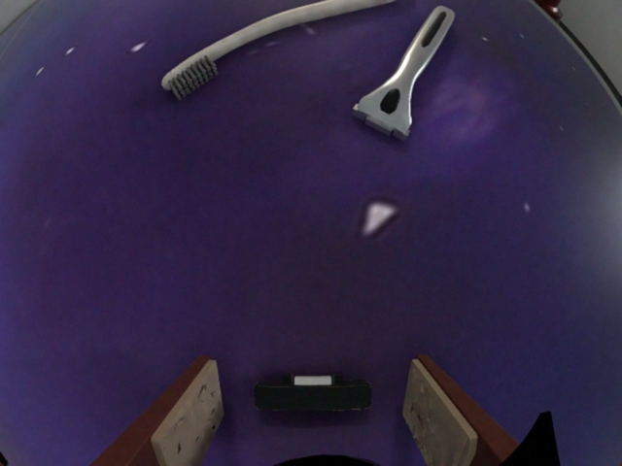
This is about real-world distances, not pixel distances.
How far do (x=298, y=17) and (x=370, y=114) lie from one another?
80 mm

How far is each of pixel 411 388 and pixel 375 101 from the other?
109mm

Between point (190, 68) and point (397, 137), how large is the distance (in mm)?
107

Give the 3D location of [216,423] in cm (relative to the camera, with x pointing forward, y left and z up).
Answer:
(6.7, 2.9, -5.8)

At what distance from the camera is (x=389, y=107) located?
0.103 metres

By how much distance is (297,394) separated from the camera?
0.079 m

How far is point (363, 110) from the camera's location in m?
0.107

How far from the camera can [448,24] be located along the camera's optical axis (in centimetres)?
11.9

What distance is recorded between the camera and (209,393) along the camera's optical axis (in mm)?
66

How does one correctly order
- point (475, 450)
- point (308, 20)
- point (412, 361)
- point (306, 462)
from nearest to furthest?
point (306, 462) < point (475, 450) < point (412, 361) < point (308, 20)

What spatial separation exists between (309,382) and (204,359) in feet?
0.114

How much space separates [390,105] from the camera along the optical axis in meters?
0.103

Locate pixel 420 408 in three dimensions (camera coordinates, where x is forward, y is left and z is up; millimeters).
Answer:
(62, -31, -49)

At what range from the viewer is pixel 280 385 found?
80 mm

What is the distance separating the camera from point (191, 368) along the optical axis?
0.218 feet

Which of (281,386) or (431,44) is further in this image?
(431,44)

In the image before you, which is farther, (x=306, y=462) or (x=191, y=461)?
(x=191, y=461)
